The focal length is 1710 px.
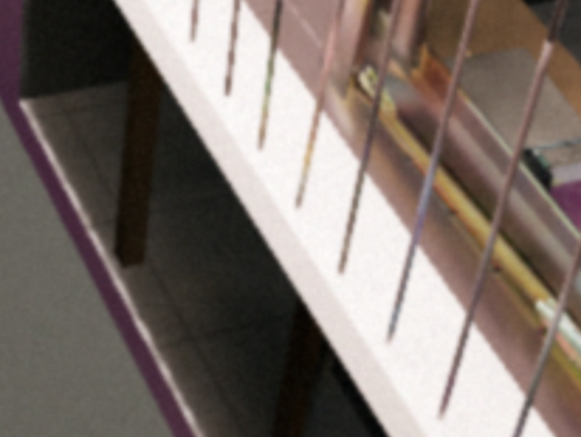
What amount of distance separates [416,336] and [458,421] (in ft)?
0.36

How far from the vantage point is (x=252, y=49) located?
1980 mm

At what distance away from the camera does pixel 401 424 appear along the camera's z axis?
163.1cm

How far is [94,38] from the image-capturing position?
11.322 ft

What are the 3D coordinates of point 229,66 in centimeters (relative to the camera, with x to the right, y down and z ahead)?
(-6.7, -16.8, 187.6)

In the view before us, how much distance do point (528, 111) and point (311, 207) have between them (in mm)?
486

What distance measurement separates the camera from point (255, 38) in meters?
2.00

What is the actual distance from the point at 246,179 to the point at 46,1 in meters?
1.59

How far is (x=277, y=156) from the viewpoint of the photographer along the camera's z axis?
184.7 cm

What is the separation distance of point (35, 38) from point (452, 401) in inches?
76.93

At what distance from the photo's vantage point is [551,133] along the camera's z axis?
97.98 inches

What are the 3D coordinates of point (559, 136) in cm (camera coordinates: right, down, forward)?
(39.1, -11.9, 248.7)

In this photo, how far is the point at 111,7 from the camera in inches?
134.45

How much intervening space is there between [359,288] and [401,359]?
98 mm

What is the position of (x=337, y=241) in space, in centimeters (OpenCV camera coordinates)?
(4.8, 2.3, 176.2)

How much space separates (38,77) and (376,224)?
1797mm

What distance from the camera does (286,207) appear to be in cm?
178.9

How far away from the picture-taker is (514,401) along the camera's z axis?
163.3 cm
